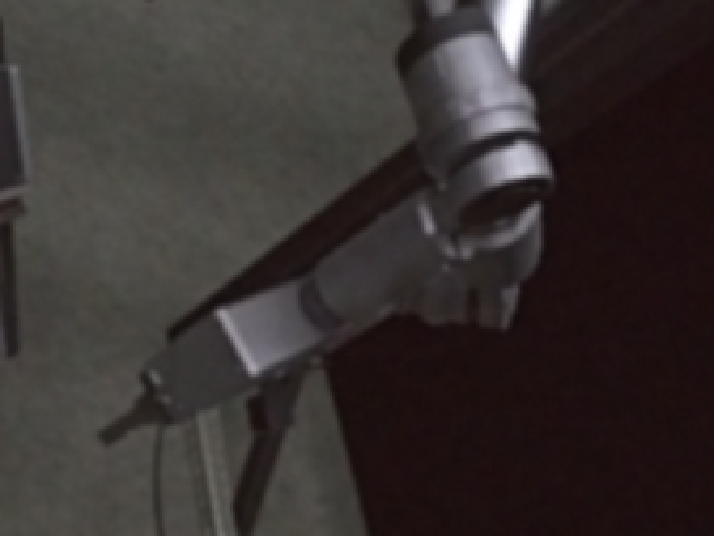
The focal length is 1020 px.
- Give me the direct distance from the surface at (317, 252) to the surface at (605, 234). Reply in plain English.
- The distance separating the surface at (317, 252) and the surface at (605, 234) is roughly 0.38m.
- What's the camera depth reading for the surface at (600, 205)? Reply in plain English.
- The surface at (600, 205) sits 1.40m from the camera.
- How far do you reckon the surface at (613, 145) is from the surface at (432, 406)? Reply in plain English.
- The vector from the surface at (613, 145) to the surface at (432, 406) has a length of 0.45m.
- Tell me how far it is between the surface at (663, 500) and the surface at (553, 367). Reply in plain English.
- In the real scene, the surface at (663, 500) and the surface at (553, 367) are separated by 0.24m, point to point.
- What depth would a depth sensor at the camera report for the surface at (605, 234)? Reply in plain English.
- The range from the camera to the surface at (605, 234) is 1.39m.
